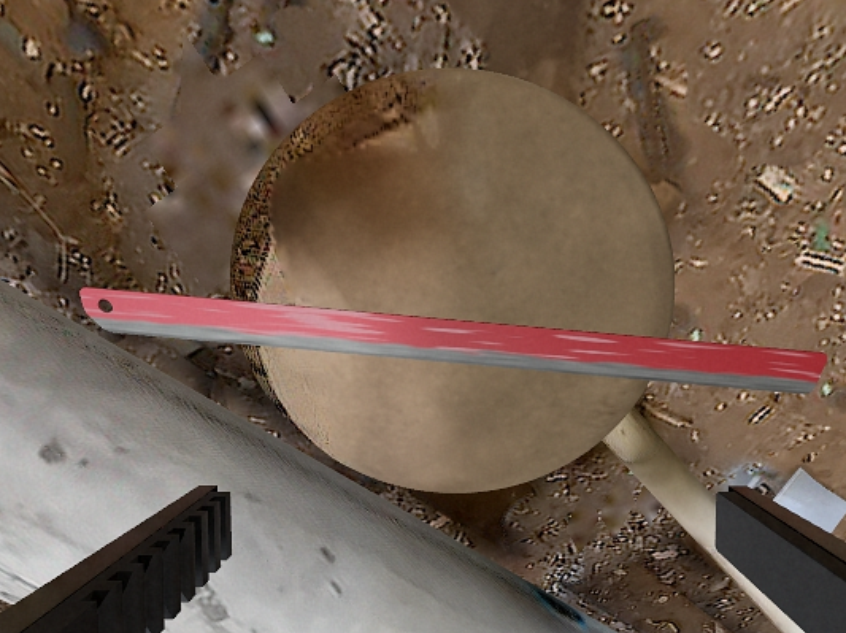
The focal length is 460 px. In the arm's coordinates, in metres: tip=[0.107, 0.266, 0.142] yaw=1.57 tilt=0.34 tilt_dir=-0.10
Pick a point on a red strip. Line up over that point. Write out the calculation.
Red strip: at (470, 349)
Going straight down, the gripper lands at: (472, 329)
Offset right in the picture ≈ -0.001 m
Offset up in the picture ≈ -0.009 m
Picture right, in the arm's axes = (cos(yaw), sin(yaw)) = (cos(1.57), sin(1.57)) = (0.001, 1.000)
Picture up, in the arm's axes = (-sin(yaw), cos(yaw)) = (-1.000, 0.001)
Move = offset right * picture right + offset up * picture up = -0.001 * (0.001, 1.000) + (-0.009) * (-1.000, 0.001) = (0.009, -0.001) m
New position = tip + move = (0.107, 0.266) + (0.009, -0.001) = (0.116, 0.265) m
Distance to move = sqrt(0.009^2 + (-0.001)^2) = 0.009 m
Already lined up (within 0.02 m)? 0.009 < 0.02, so yes
